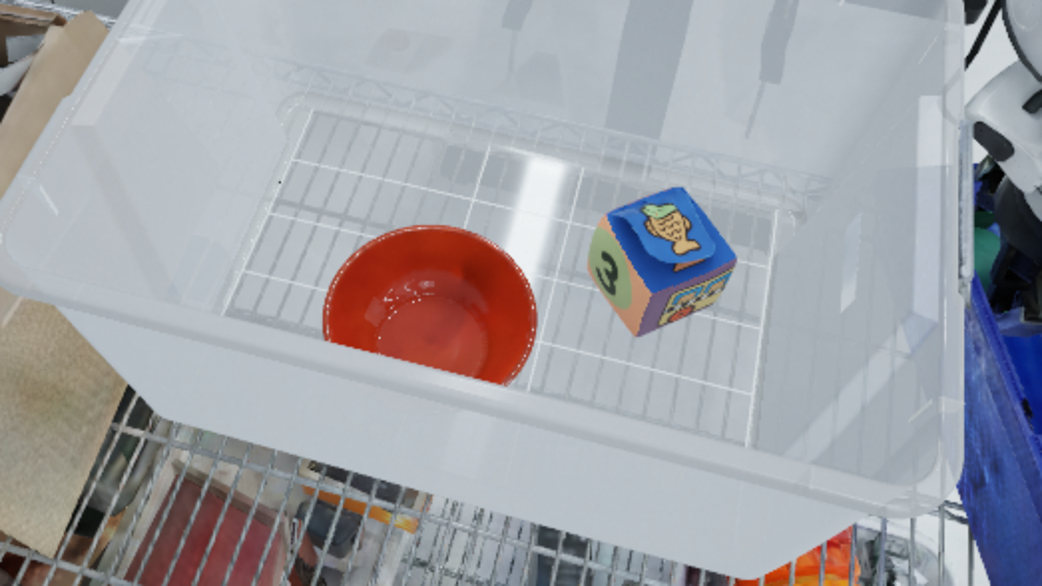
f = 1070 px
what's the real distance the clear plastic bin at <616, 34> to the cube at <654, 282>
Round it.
~20 centimeters.

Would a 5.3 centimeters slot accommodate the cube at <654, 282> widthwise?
No.

